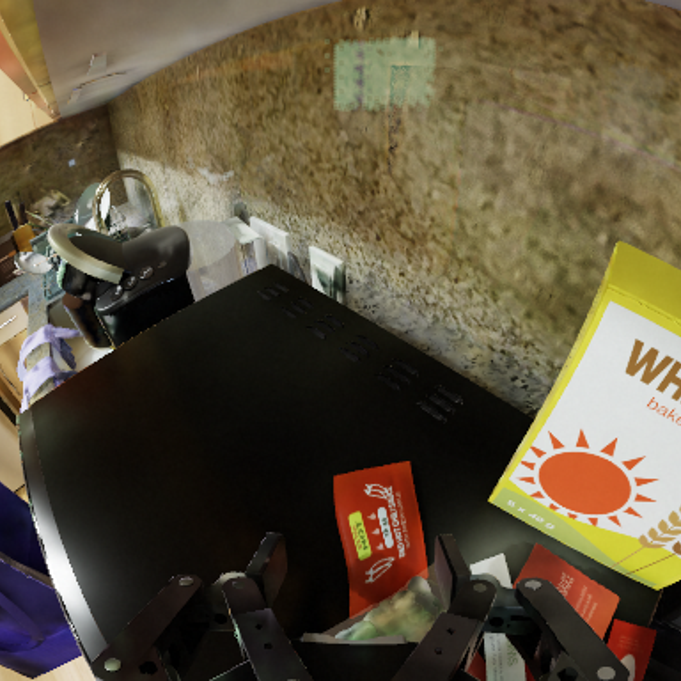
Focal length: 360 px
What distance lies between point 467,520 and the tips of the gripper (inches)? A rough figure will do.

About 3 in

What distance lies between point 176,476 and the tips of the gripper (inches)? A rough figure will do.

About 5 in

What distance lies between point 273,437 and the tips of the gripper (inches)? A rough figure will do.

About 4 in

